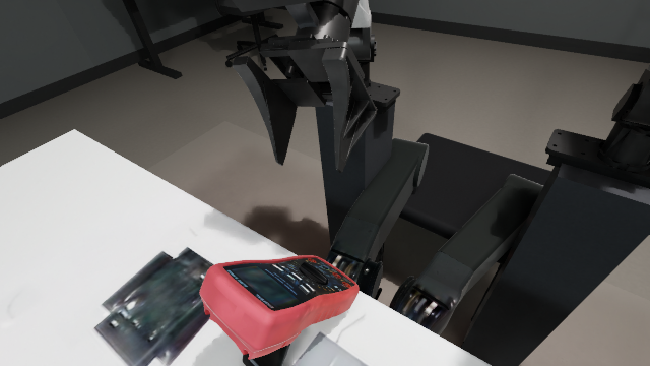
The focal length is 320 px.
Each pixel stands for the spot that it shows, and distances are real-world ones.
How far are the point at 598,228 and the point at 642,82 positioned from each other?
0.229 metres

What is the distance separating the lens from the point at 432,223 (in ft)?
2.942

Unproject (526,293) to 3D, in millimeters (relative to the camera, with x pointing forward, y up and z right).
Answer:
(709, -243, 445)

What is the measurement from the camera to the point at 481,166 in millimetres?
1036

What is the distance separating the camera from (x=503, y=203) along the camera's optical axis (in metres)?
0.753

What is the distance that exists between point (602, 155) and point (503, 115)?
1.640 meters

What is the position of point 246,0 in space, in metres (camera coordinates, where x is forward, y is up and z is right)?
(0.286, 0.163, -0.070)

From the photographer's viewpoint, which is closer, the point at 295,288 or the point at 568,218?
the point at 295,288

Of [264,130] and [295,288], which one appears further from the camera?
[264,130]

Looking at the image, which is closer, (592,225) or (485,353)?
(592,225)

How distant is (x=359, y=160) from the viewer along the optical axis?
2.576 ft

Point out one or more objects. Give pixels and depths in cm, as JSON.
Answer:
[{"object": "red multimeter", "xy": [314, 294], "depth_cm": 30.0}]

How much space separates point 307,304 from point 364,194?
57.0 cm

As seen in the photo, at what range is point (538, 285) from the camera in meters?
0.674

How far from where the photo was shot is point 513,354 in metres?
0.872

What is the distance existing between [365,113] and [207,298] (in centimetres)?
23.9

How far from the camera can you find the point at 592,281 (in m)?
0.590

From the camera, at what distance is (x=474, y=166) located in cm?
103.8
